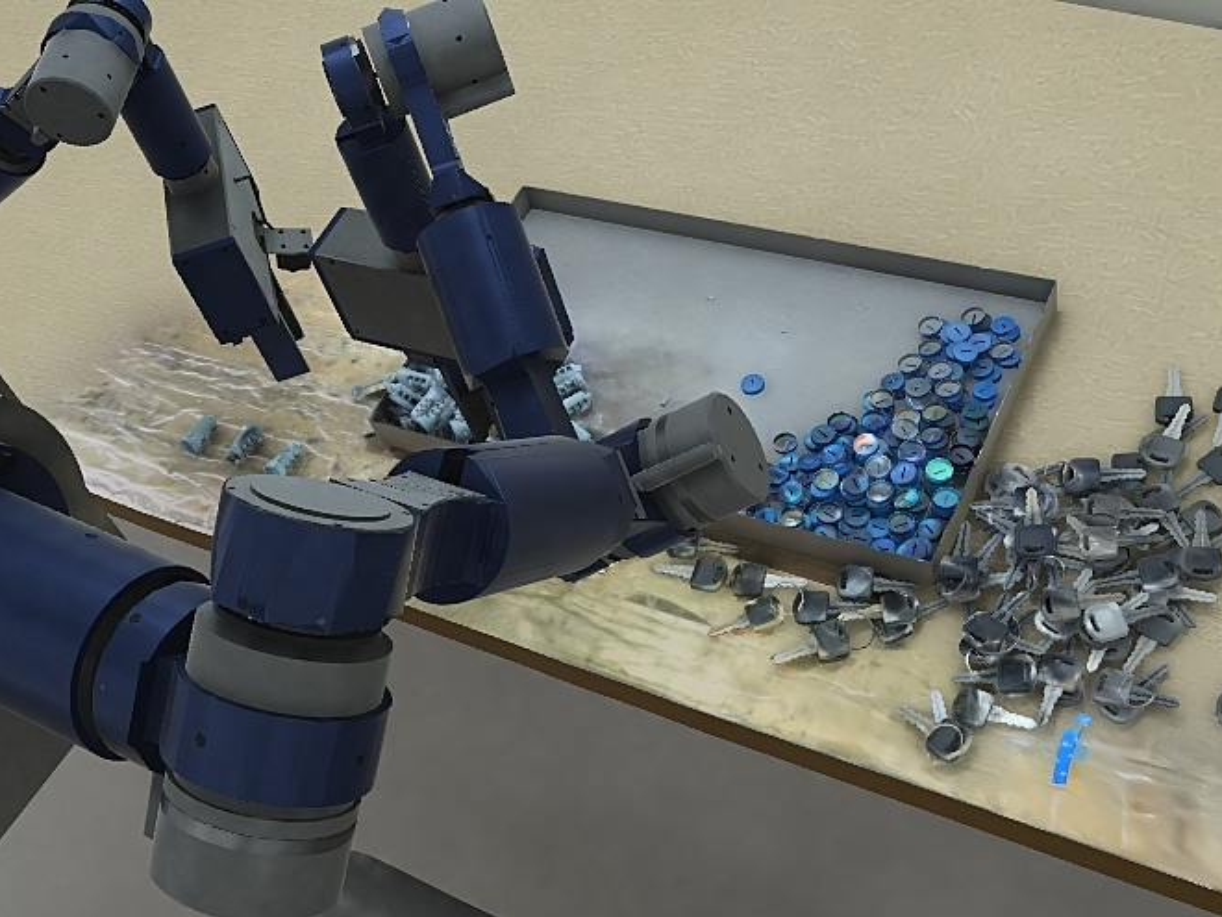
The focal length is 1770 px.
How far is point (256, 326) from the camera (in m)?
1.227
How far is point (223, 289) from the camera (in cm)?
119.6
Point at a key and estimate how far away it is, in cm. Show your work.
Pixel: (1106, 617)
Endpoints: (1085, 627), (1168, 606)
Span in pixels = sqrt((1168 - 1085)**2 + (627 - 606)**2) = 86 px
Actual span ~ 5.5 cm
Distance = focal length * actual span / span in pixels = 1770 * 5.5 / 86 = 113.2 cm
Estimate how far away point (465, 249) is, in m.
0.958
